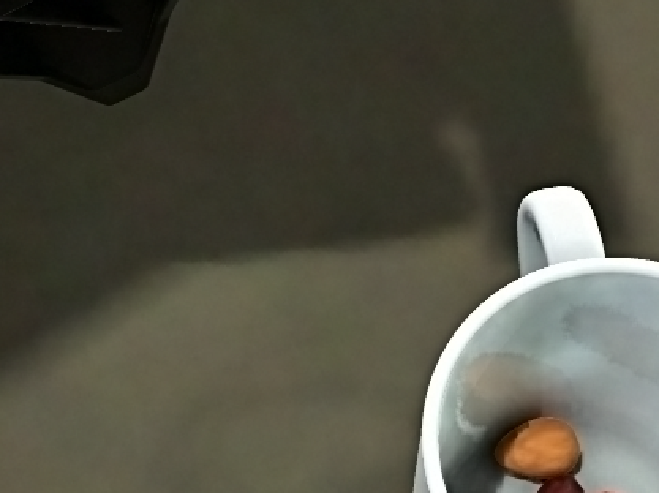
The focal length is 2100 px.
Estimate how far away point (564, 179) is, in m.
0.551
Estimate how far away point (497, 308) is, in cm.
44.6
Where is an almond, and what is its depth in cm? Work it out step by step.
Location: (546, 444)
Endpoints: (496, 447), (579, 447)
Size in the image = 579 - 496 = 83 px
Physical size ≈ 2.0 cm
Distance = focal length · physical size / size in the image = 2100 · 2.0 / 83 = 50.6 cm
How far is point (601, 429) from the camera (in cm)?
50.8
